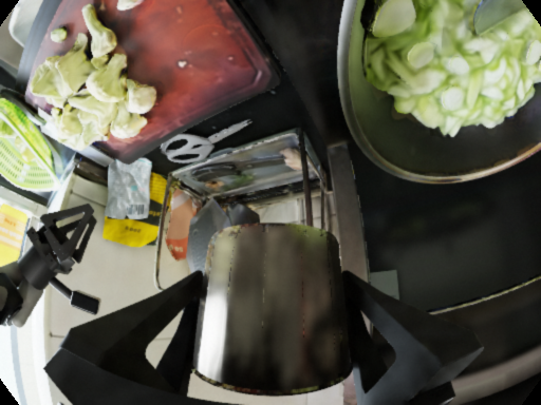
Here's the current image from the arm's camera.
In this image, the depth of the rack located at (278, 176) is roughly 0.50 m.
In this photo, of the frying pan located at (410, 155) and the steel cup located at (249, 306), the one closer to the camera is the steel cup.
Of the sliced green vegetables located at (478, 72) and point (415, 265), the lower depth value goes to the sliced green vegetables located at (478, 72).
The range from the camera to point (334, 326) is 0.07 m.
In terms of distance to the camera, between point (436, 324) and point (481, 76) the larger belongs to point (481, 76).
The estimated depth of the cauliflower floret located at (100, 88) from the camera is 0.18 m.
